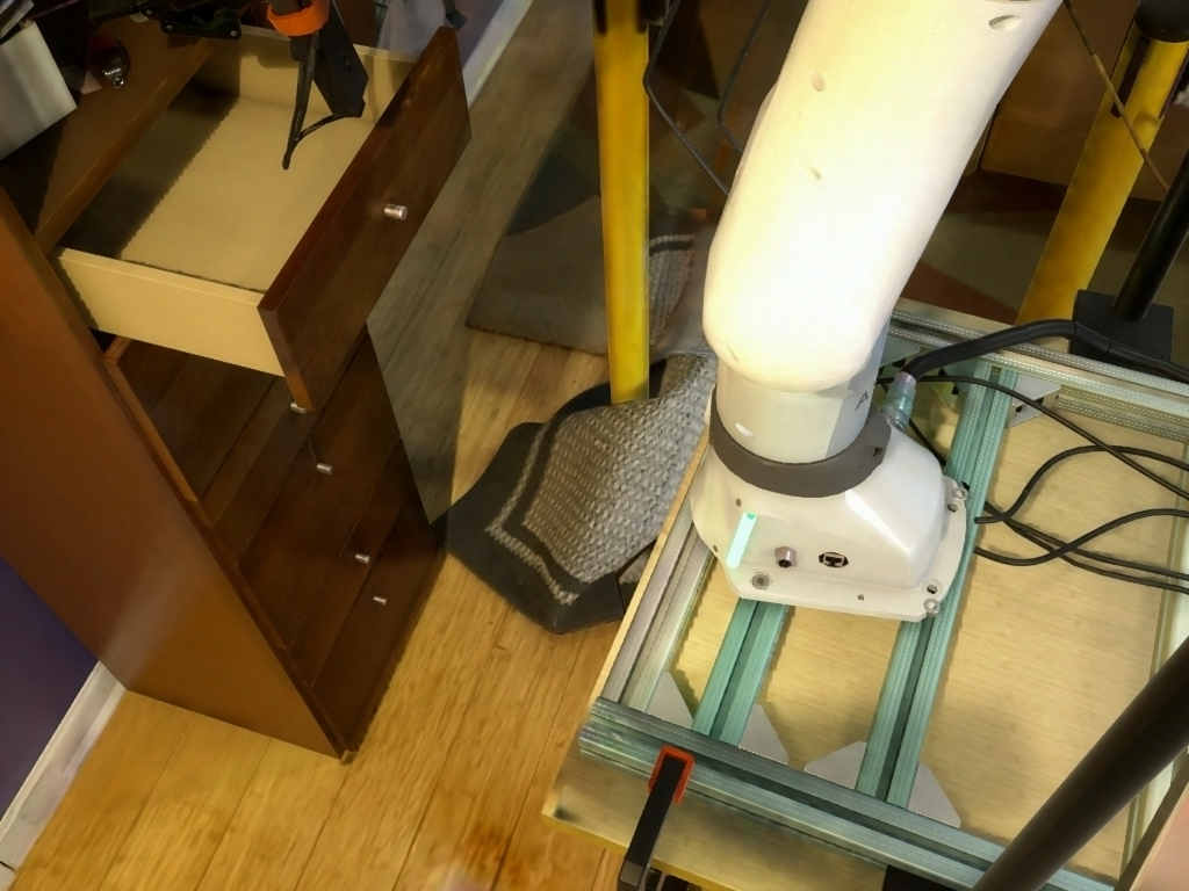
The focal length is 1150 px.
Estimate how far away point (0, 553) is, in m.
1.497
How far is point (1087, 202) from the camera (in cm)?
127.8
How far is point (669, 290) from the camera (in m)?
2.200
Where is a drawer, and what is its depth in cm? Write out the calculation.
Location: (383, 592)
Endpoints: (327, 722), (424, 511)
Size in the image = √((424 - 327)² + (722 - 511)²) = 232 px
Real size ≈ 35.3 cm
Distance from the camera = focal length × real size / size in the image = 1150 × 35.3 / 232 = 175.0 cm
